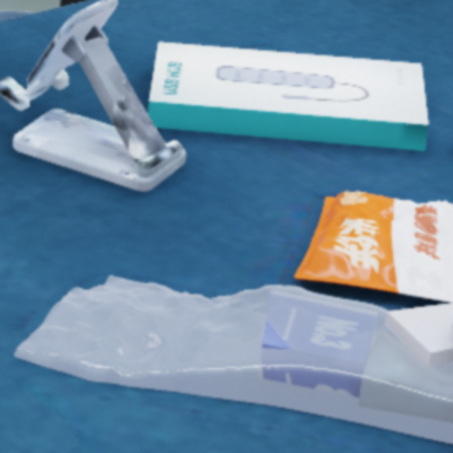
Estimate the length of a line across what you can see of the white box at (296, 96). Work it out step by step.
Real span ≈ 19.3 cm
Opposite edges: (151, 84), (425, 107)
Span in pixels = √((425 − 151)² + (107 − 84)²) = 275 px
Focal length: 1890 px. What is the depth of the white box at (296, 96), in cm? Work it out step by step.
Distance = focal length × real span ÷ span in pixels = 1890 × 19.3 ÷ 275 = 132.6 cm
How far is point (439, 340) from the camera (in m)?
1.010
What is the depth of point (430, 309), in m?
1.041
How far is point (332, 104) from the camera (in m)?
1.326
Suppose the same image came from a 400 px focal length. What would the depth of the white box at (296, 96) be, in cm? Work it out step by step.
Distance = focal length × real span ÷ span in pixels = 400 × 19.3 ÷ 275 = 28.1 cm
